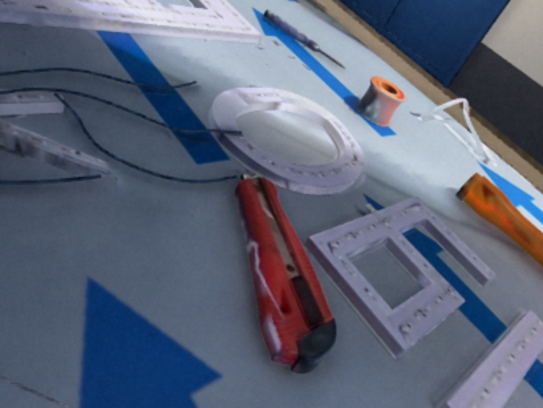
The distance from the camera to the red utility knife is 0.247 meters.
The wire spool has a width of 0.038 meters.
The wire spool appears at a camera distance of 0.536 meters.
